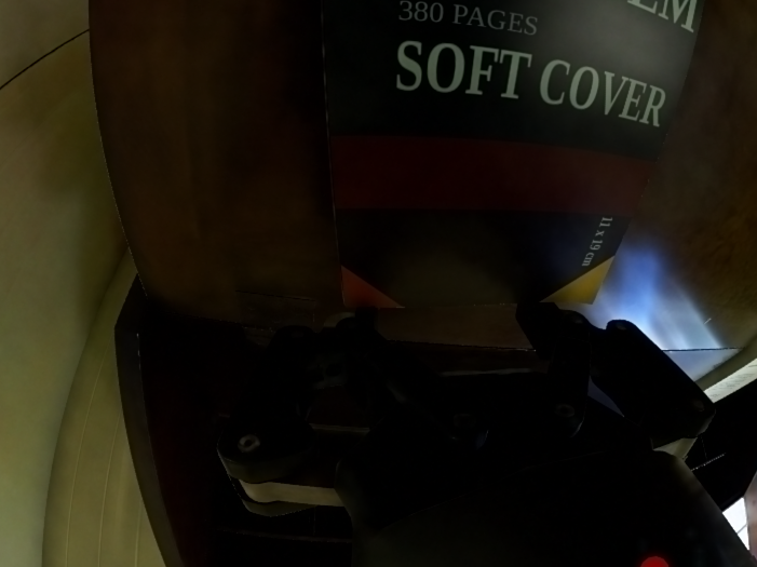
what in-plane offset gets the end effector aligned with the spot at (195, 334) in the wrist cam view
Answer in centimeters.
15.3 cm to the left, then 3.8 cm down.
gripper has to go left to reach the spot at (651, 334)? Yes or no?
No.
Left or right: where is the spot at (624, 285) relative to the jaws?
Right.
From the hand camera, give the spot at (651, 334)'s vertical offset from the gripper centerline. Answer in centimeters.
5.8 cm down.
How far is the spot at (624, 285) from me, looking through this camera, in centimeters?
About 18.6 cm.
